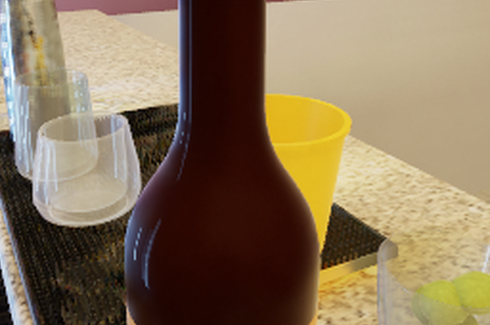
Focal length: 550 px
Does the low tumbler at (64, 176) fit in 20 centimetres of space side to side? Return a boolean.
true
Need depth of the low tumbler at (64, 176) from the camera. Use cm. Roughly is fine. Digits only.
48
